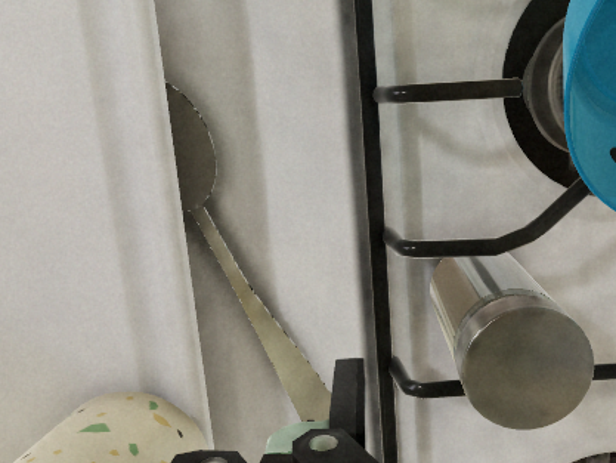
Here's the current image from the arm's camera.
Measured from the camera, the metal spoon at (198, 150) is 27.4 cm away.
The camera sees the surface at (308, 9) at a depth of 26.4 cm.
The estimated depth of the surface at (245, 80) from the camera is 27.2 cm.
